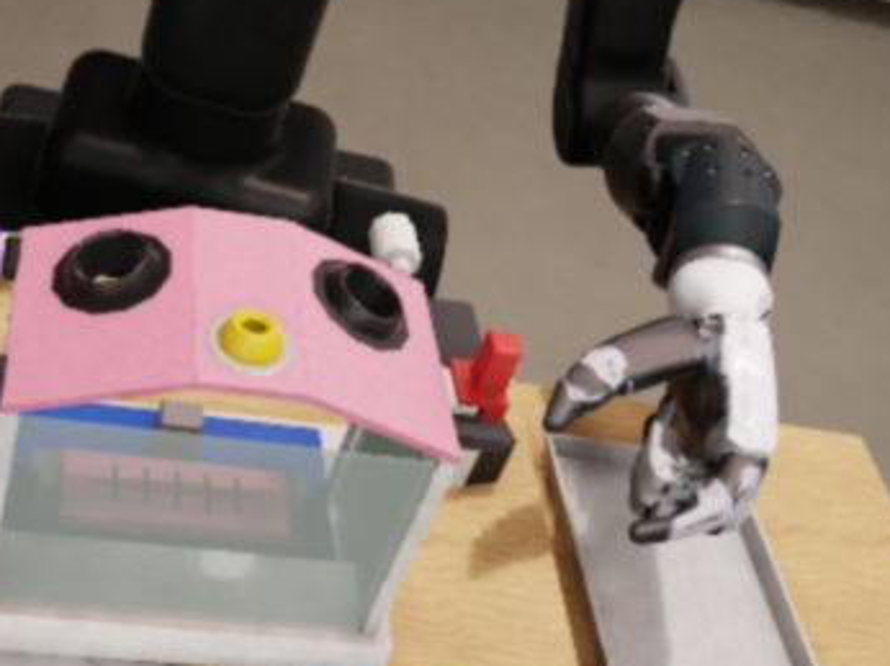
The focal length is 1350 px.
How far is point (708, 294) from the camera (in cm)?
71.6
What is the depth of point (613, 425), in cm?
85.4
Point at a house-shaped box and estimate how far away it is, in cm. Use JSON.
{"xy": [163, 582], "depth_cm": 58.3}
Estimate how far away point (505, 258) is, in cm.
216.0
